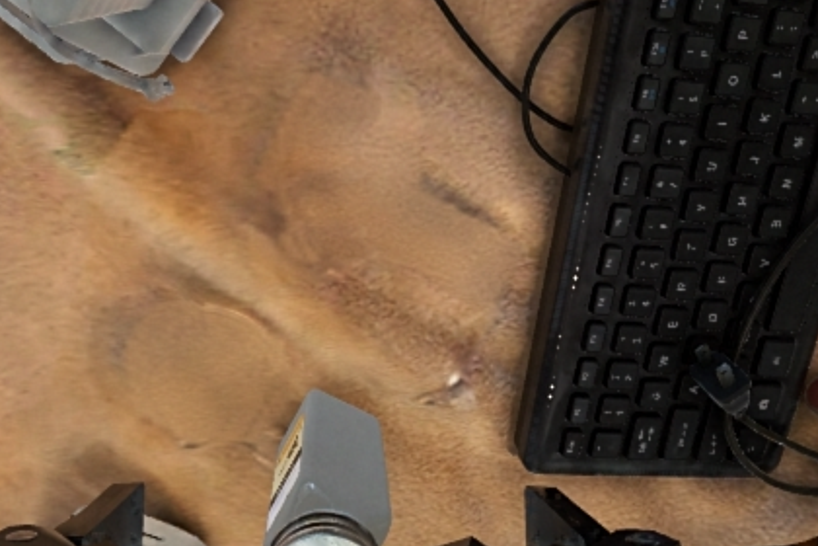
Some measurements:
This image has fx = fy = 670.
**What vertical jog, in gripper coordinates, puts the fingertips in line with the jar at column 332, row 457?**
You'd move 1.4 centimeters down.

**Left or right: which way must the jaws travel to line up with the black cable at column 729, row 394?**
Right, no doubt.

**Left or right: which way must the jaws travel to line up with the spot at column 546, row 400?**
Right, no doubt.

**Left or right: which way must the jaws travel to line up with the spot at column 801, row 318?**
Right, no doubt.

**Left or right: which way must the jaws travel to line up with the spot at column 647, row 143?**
Right, no doubt.

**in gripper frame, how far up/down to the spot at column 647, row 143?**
Go 12.0 centimeters up.

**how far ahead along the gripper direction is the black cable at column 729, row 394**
It's 13.9 centimeters.

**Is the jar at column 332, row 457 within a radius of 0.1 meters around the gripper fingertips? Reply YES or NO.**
NO

